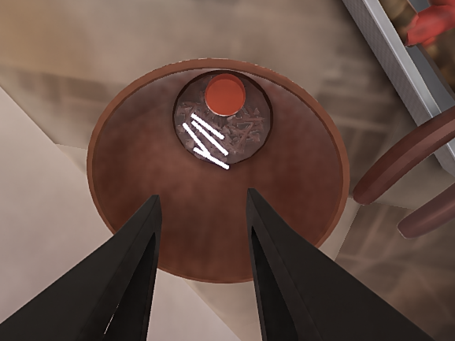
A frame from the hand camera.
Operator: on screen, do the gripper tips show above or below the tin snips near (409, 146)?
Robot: below
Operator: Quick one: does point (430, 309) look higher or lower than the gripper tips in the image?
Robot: lower
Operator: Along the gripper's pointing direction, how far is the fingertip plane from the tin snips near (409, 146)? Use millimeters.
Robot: approximately 57 mm
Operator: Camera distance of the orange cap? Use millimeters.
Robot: approximately 190 mm
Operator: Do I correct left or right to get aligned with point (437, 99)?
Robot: right
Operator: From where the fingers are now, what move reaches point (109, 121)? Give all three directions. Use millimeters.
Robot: left: 43 mm / up: 25 mm / forward: 26 mm
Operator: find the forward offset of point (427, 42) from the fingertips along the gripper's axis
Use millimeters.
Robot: approximately 94 mm
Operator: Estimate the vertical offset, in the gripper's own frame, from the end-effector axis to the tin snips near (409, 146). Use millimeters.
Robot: down: 11 mm
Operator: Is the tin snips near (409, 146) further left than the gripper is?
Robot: no
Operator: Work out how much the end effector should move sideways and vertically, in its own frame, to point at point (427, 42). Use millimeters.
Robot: right: 140 mm / up: 44 mm
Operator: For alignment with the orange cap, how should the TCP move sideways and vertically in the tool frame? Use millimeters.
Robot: right: 9 mm / up: 9 mm
